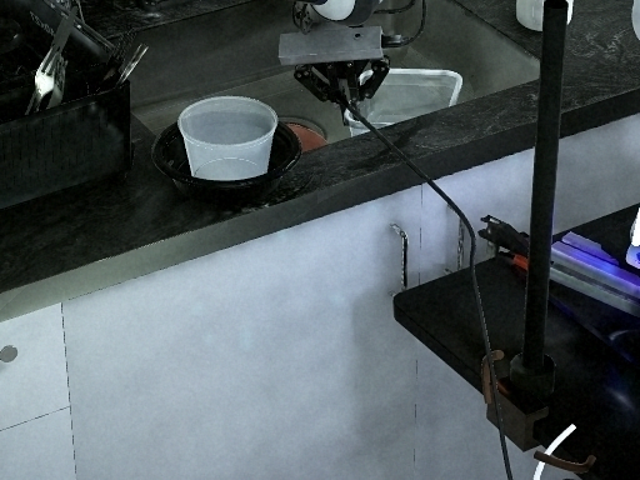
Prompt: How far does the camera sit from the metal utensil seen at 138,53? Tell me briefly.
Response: It's roughly 7.8ft from the lens.

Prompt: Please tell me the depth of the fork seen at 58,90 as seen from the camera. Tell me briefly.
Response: It's 7.7ft away.

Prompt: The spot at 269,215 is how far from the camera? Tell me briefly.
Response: Approximately 8.1ft.

